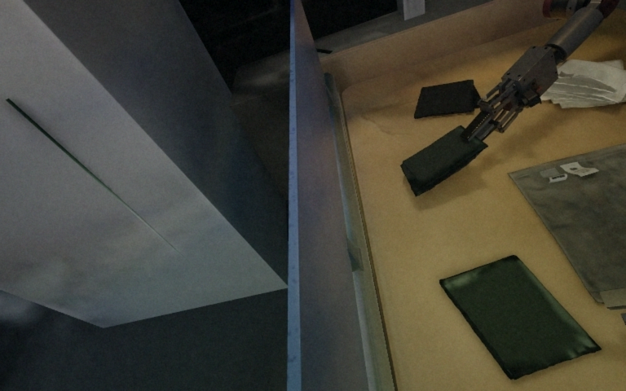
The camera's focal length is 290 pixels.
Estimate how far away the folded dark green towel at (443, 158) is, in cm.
66.4
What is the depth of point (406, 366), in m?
0.485
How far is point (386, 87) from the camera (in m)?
1.029
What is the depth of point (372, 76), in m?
1.173
